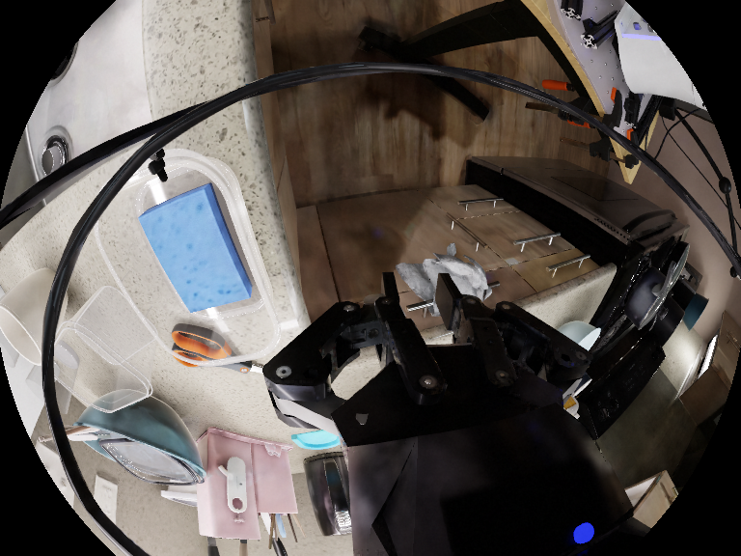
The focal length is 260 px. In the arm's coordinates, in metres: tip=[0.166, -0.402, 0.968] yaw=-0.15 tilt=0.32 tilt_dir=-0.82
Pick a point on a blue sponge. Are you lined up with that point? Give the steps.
Blue sponge: pixel (223, 277)
Going straight down, the gripper lands at: (315, 141)
Offset right in the picture ≈ -0.146 m
Offset up in the picture ≈ -0.018 m
Picture right, in the arm's axes = (cos(yaw), sin(yaw)) = (cos(-0.15), sin(-0.15)) = (0.989, -0.149)
Picture up, in the arm's axes = (-sin(yaw), cos(yaw)) = (0.149, 0.989)
Move = offset right * picture right + offset up * picture up = -0.146 * (0.989, -0.149) + (-0.018) * (0.149, 0.989) = (-0.147, 0.004) m
New position = tip + move = (0.166, -0.402) + (-0.147, 0.004) = (0.019, -0.398) m
Length of the move = sqrt((-0.147)^2 + 0.004^2) = 0.147 m
Lined up (within 0.02 m)? 0.147 >= 0.02, so no
